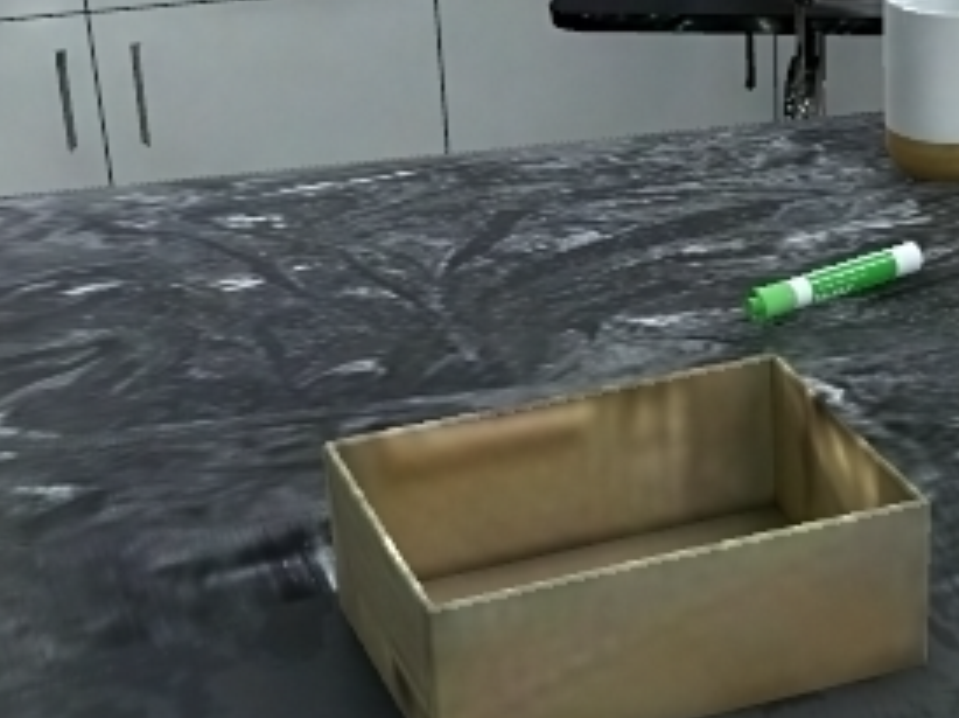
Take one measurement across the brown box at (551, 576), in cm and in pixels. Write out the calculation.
Real size ≈ 26.8 cm
Endpoints: (346, 618), (930, 501)
Size in the image = √((930 − 346)² + (618 − 501)²) = 596 px
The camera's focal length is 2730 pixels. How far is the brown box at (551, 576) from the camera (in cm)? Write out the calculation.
Distance from the camera = focal length × real size / size in the image = 2730 × 26.8 / 596 = 122.8 cm
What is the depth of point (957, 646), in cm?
123.6
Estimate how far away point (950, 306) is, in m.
1.56
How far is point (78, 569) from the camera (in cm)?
134.1
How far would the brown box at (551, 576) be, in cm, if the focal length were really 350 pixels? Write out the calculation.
Distance from the camera = focal length × real size / size in the image = 350 × 26.8 / 596 = 15.7 cm
